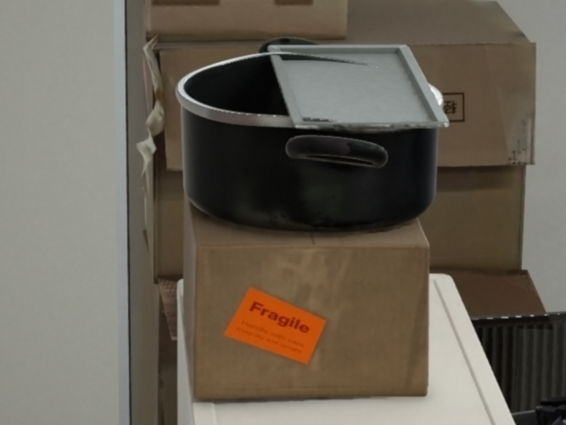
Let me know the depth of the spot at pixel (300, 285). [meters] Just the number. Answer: 2.31
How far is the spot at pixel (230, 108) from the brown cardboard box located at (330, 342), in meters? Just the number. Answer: 0.29
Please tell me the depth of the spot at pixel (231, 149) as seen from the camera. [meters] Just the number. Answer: 2.32
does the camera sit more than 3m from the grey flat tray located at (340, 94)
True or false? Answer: false
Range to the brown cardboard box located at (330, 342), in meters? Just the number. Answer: 2.33
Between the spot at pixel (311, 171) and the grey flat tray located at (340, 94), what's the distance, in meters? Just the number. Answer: 0.11
